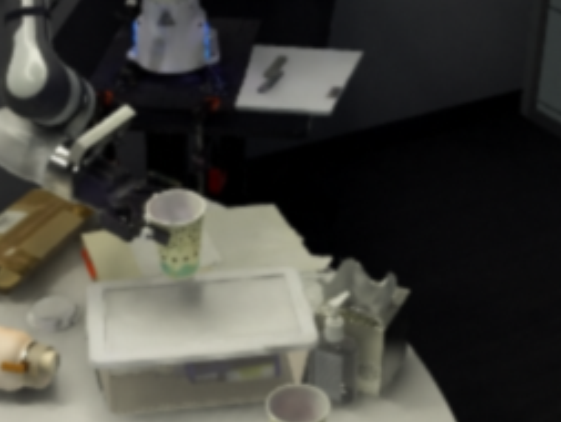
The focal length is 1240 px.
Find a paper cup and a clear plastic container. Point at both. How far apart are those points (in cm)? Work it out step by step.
Paper cup: at (171, 216), depth ≈ 186.7 cm
Clear plastic container: at (156, 380), depth ≈ 181.7 cm
Offset in the image plane ≈ 23.8 cm
Depth offset = 186.7 - 181.7 = 5.0 cm
Straight-line distance = √(offset in the image plane² + depth offset²) = √(23.8² + 5.0²) = 24.3 cm
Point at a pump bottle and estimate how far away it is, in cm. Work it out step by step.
Pixel: (324, 372)
Edge pixels: (310, 366), (356, 368)
Size in the image = √((356 - 310)² + (368 - 366)²) = 46 px
Actual size ≈ 7.0 cm
Distance from the camera = focal length × actual size / size in the image = 1240 × 7.0 / 46 = 188.7 cm
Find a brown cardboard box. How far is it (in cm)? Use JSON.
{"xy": [21, 232], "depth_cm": 217.3}
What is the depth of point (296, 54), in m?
2.622
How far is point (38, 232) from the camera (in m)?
2.165
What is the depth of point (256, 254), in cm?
214.9
